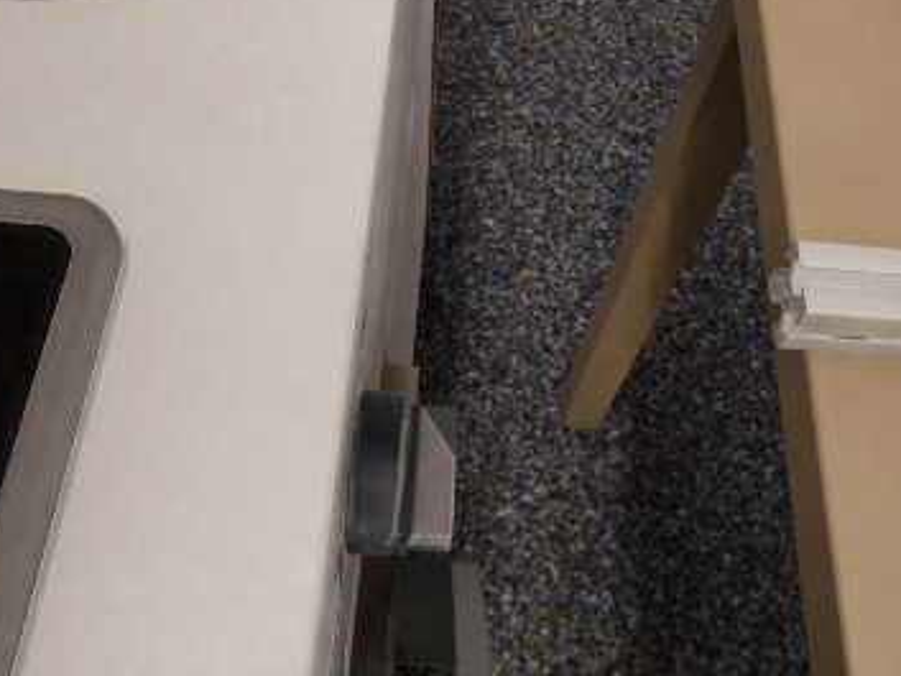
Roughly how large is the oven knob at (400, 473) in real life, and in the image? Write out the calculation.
Actual size ≈ 3.1 cm
Opposite edges: (397, 547), (405, 395)
Size in the image = sqrt((405 - 397)^2 + (547 - 395)^2) = 152 px
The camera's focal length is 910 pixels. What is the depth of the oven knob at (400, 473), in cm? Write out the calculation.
Distance from the camera = focal length * actual size / size in the image = 910 * 3.1 / 152 = 18.6 cm
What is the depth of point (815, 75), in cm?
27.0
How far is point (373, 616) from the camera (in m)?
0.23
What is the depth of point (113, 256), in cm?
16.6
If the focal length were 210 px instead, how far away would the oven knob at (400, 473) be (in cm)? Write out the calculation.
Distance from the camera = focal length * actual size / size in the image = 210 * 3.1 / 152 = 4.3 cm
